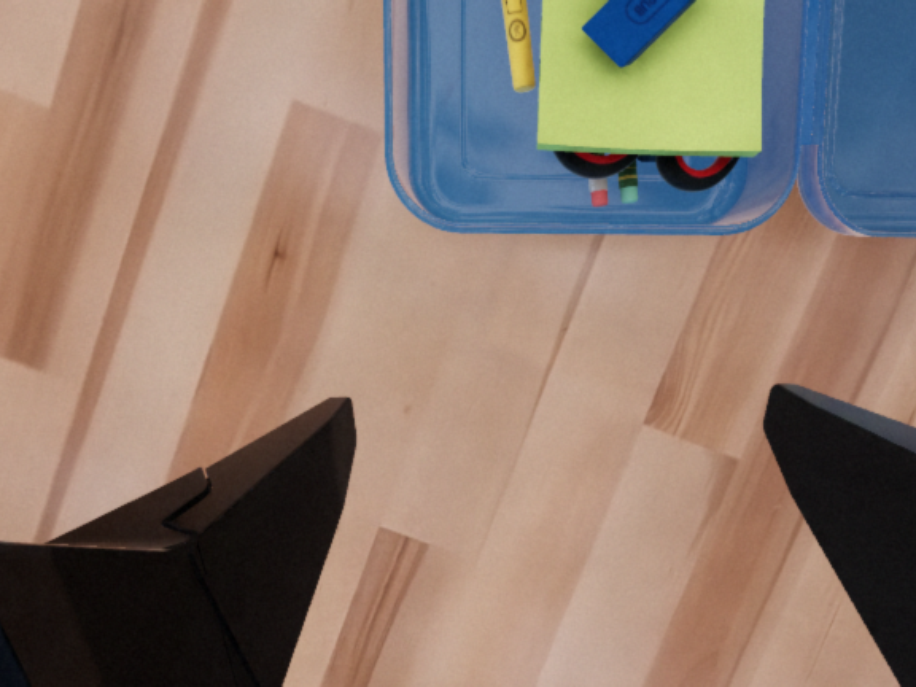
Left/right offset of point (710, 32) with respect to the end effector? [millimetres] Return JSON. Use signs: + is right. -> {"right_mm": 62}
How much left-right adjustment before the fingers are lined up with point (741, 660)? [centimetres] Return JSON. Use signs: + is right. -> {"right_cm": 9.6}
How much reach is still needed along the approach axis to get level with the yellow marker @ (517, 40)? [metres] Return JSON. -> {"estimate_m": 0.138}
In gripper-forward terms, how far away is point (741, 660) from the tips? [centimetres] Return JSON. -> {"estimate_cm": 7.9}
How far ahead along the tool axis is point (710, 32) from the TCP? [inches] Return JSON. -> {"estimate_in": 4.8}
